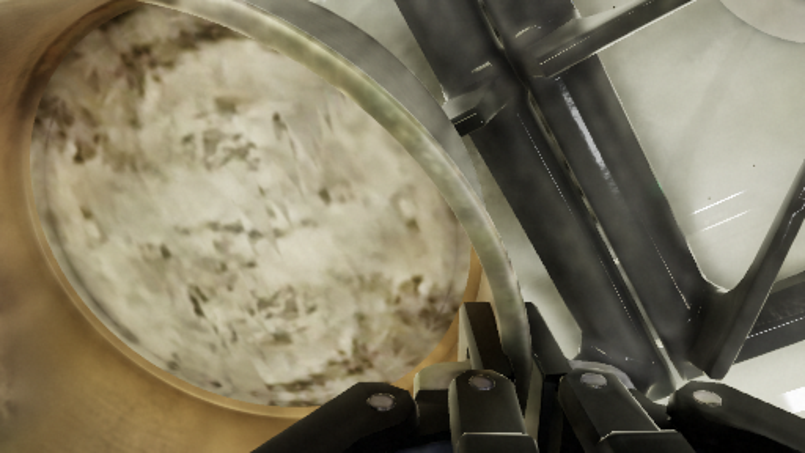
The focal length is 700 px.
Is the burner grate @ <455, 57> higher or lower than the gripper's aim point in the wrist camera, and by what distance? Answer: 64 mm up
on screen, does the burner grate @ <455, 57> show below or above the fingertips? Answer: above
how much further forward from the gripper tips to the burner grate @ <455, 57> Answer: about 58 mm
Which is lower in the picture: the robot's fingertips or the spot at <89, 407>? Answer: the spot at <89, 407>
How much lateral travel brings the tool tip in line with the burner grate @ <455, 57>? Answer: 5 mm left
